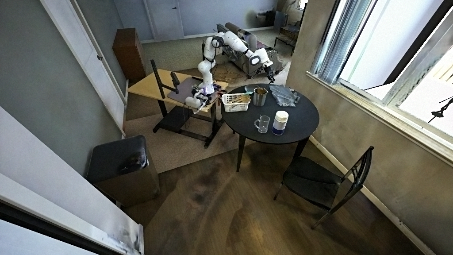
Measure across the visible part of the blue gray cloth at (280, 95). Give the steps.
Actual span ≈ 29.5 cm
Opposite edges: (272, 95), (296, 95)
Span in the image = 296 - 272 = 24 px
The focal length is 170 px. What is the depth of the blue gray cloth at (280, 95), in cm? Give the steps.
Distance = focal length · actual span / span in the image = 170 · 29.5 / 24 = 209.0 cm
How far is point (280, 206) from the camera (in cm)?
184.0
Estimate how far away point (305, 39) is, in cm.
216.2
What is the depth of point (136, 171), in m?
1.473
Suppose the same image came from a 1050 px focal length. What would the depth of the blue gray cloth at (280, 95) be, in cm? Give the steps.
Distance = focal length · actual span / span in the image = 1050 · 29.5 / 24 = 1290.6 cm
